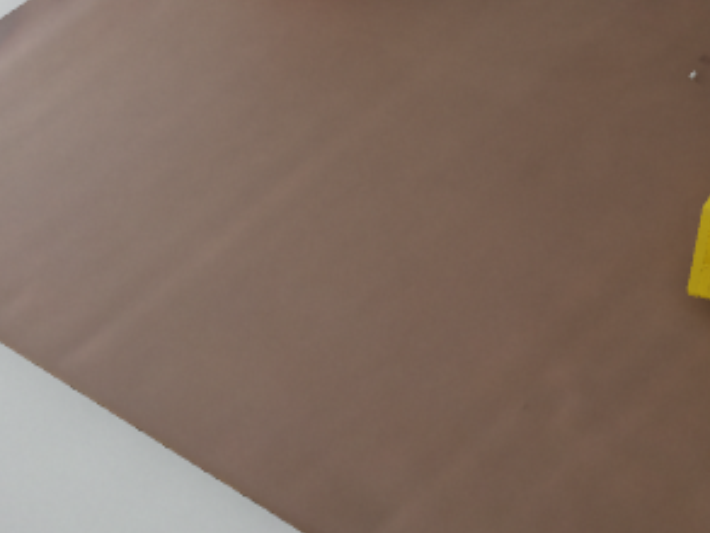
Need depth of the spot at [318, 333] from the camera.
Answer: 7.6 feet
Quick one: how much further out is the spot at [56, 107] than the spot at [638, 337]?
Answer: 1.1 feet
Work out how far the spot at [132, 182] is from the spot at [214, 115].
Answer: 0.3 feet
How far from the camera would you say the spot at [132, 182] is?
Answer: 8.2 feet
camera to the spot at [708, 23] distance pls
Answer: 8.3 feet
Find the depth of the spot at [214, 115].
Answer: 8.4 feet
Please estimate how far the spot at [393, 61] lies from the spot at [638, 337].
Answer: 1.4 feet
